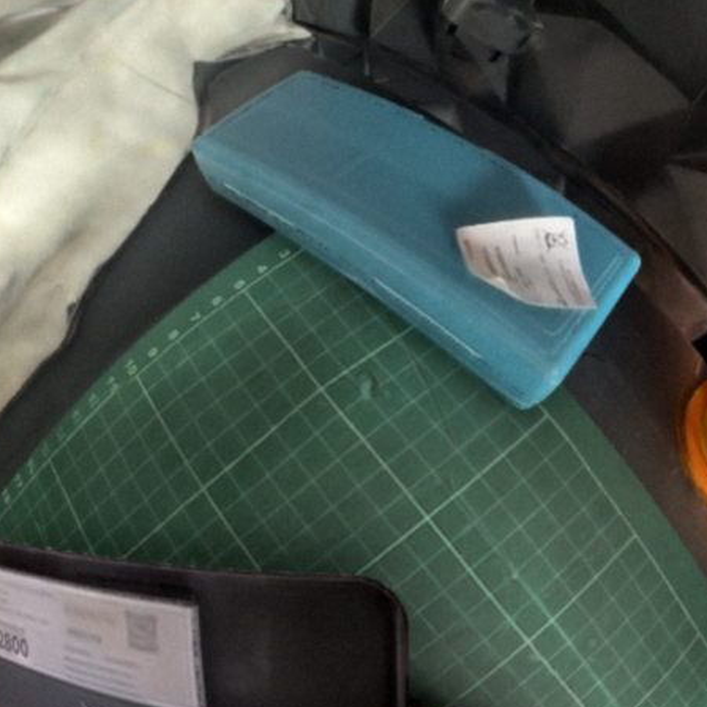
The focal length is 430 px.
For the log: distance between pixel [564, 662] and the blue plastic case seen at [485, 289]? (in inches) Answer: 4.5
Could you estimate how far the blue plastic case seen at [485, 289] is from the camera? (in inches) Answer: 4.5
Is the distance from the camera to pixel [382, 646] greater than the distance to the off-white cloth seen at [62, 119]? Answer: No
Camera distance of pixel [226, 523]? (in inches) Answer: 4.7
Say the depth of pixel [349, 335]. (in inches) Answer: 5.6
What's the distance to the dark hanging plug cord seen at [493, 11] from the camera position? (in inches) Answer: 4.2
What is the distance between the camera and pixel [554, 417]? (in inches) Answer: 4.9
